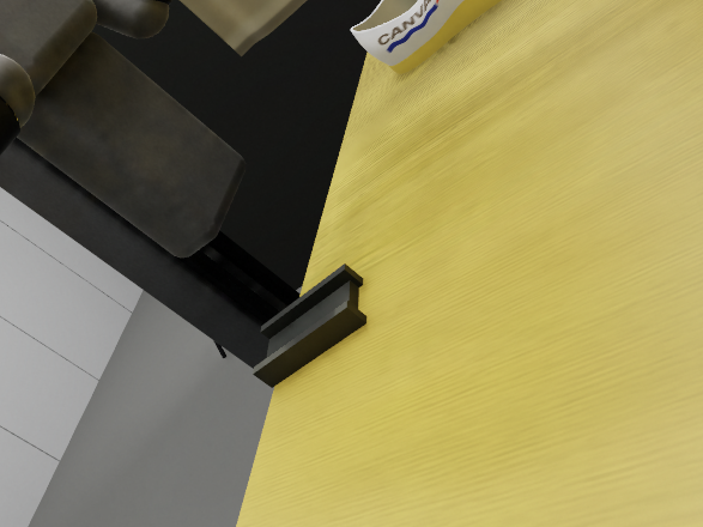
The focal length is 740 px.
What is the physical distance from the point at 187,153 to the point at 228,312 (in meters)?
0.260

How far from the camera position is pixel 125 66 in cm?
93.8

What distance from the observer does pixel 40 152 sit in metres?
0.880

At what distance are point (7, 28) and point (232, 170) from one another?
0.338m

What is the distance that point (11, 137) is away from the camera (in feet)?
2.283

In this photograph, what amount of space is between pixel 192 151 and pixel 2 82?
12.35 inches

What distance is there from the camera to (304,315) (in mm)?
533

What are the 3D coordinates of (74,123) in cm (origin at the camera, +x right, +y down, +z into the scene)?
(-32.9, -16.6, 84.6)

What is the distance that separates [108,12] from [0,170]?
261mm

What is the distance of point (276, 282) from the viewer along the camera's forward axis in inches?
45.16

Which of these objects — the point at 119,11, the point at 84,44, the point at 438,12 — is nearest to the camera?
the point at 438,12

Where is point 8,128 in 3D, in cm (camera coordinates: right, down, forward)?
(-33.2, -13.1, 68.5)

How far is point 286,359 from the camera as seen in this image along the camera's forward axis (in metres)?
0.504

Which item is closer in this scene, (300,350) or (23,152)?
(300,350)

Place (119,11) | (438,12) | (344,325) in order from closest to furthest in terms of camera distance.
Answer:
1. (344,325)
2. (438,12)
3. (119,11)

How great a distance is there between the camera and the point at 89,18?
89.4 cm

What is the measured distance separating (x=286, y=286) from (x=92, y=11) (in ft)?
1.623

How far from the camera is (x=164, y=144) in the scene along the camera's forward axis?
0.931 m

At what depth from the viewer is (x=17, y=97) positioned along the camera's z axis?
0.687 metres

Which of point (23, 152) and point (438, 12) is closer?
point (438, 12)

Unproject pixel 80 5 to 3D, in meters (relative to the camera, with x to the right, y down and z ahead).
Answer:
(-0.336, -0.321, 0.883)

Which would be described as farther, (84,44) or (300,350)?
(84,44)

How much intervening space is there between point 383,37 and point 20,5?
0.437m
